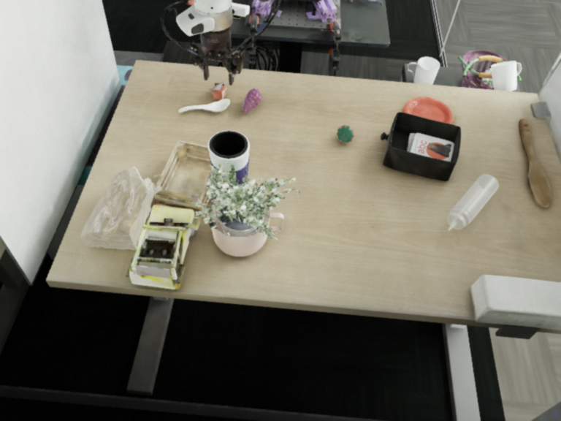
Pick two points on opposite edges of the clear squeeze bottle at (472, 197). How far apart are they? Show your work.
True size ≈ 4.9 cm
Opposite edges: (466, 192), (483, 206)
Size in pixels = √((483 − 466)² + (206 − 192)²) = 22 px
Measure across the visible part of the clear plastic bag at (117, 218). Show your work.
True size ≈ 17.7 cm
Opposite edges: (105, 247), (138, 172)
Size in pixels = √((138 − 105)² + (247 − 172)²) = 82 px
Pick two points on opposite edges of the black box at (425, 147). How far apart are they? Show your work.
True size ≈ 19.3 cm
Opposite edges: (380, 136), (458, 155)
Size in pixels = √((458 − 380)² + (155 − 136)²) = 80 px
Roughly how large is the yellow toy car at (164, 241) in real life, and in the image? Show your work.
True size ≈ 18.0 cm
Opposite edges: (151, 286), (175, 207)
Size in pixels = √((175 − 151)² + (286 − 207)²) = 83 px
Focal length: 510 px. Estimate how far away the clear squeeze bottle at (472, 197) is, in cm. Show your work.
Depth = focal length × true size ÷ size in pixels = 510 × 4.9 ÷ 22 = 113.6 cm
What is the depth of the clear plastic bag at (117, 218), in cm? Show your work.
Depth = focal length × true size ÷ size in pixels = 510 × 17.7 ÷ 82 = 110.1 cm
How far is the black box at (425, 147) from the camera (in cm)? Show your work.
Depth = focal length × true size ÷ size in pixels = 510 × 19.3 ÷ 80 = 123.0 cm
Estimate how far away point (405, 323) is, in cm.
184.8
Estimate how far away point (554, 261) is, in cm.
113.6
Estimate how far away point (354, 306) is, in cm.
105.0
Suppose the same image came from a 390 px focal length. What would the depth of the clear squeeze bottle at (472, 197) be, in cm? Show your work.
Depth = focal length × true size ÷ size in pixels = 390 × 4.9 ÷ 22 = 86.9 cm
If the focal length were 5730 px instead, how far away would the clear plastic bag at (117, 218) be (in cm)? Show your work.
Depth = focal length × true size ÷ size in pixels = 5730 × 17.7 ÷ 82 = 1236.8 cm
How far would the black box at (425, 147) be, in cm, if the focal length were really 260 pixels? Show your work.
Depth = focal length × true size ÷ size in pixels = 260 × 19.3 ÷ 80 = 62.7 cm
